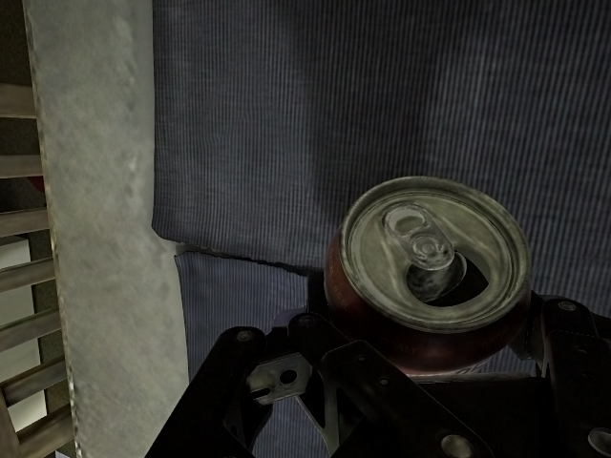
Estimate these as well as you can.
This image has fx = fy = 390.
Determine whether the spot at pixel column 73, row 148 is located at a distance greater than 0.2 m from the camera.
yes
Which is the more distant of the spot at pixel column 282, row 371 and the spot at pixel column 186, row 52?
spot at pixel column 186, row 52
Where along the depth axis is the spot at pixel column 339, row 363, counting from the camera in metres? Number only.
0.090
